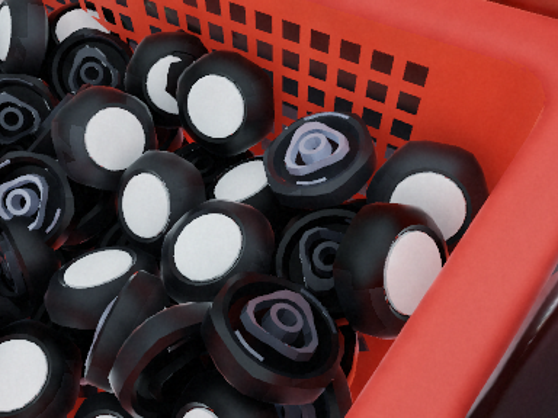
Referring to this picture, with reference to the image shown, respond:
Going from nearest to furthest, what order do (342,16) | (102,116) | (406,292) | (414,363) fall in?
(414,363)
(406,292)
(342,16)
(102,116)

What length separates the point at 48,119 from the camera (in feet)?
0.624

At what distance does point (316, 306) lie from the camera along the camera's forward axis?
0.451 ft

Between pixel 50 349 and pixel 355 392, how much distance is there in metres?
0.081

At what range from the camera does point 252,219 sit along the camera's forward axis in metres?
0.153

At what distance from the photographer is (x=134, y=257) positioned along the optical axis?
17.2 centimetres

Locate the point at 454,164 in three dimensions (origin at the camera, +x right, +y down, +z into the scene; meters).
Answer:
(0.041, -0.010, 0.142)

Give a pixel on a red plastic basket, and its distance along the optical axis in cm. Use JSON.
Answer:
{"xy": [557, 118], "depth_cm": 11.1}

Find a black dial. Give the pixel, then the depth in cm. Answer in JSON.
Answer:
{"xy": [265, 365], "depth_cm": 11.8}

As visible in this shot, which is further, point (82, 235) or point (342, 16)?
point (82, 235)

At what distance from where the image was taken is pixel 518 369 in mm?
83

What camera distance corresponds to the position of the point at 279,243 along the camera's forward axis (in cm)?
15.3

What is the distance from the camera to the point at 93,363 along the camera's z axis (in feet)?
0.462

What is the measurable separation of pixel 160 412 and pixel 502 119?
0.102 m

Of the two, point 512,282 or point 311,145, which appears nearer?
point 512,282

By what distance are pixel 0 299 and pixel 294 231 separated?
8.3 centimetres

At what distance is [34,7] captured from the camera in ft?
0.673

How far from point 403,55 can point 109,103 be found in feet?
0.280

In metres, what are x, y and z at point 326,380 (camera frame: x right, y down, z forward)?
(0.009, 0.034, 0.122)
